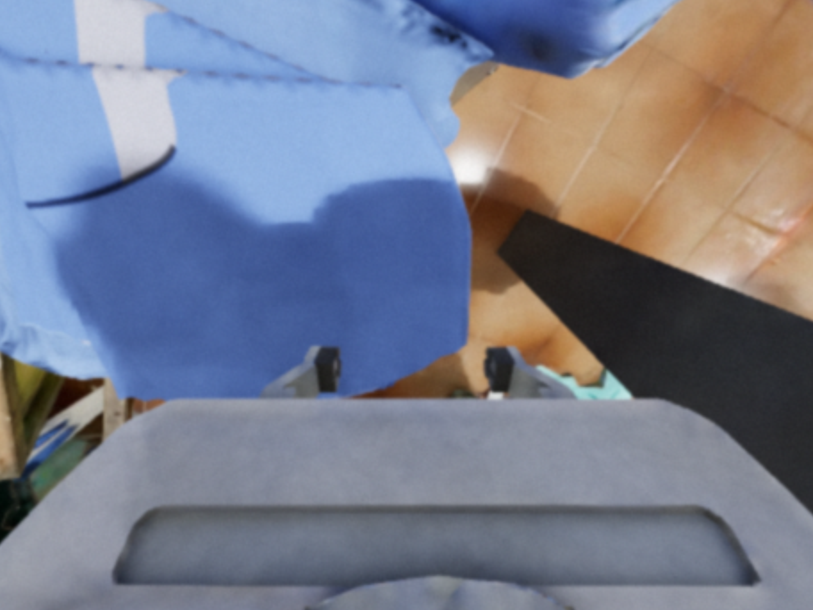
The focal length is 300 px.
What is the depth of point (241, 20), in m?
0.236
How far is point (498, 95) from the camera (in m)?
0.705
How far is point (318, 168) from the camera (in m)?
0.225
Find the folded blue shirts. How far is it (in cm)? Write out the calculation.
Location: (197, 213)
Opposite edges: (39, 222), (468, 222)
Apparent size = 468 − 39 = 429 px
True size ≈ 36.3 cm
Distance = focal length × true size ÷ apparent size = 300 × 36.3 ÷ 429 = 25.4 cm
